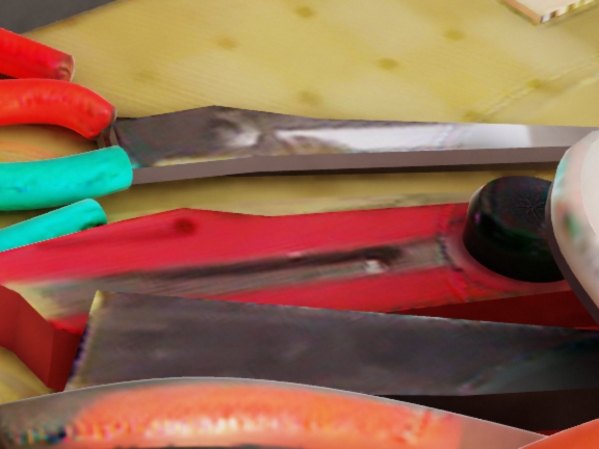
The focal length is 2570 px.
What distance separates the spot at (541, 18) from the red green scissors seen at (29, 102)? (in mm)
Answer:
134
Calculate the distance from the spot at (557, 320) to the spot at (206, 153). (in mm)
Answer:
78
what is distance of the red green scissors seen at (29, 102) to the camera
(in mm)
Answer:
514
Estimate the camera's range to the spot at (319, 444). (in mm)
Answer:
405
Please identify which of the spot at (541, 18) and the spot at (385, 261) is nearest the camera.
Answer:
spot at (385, 261)
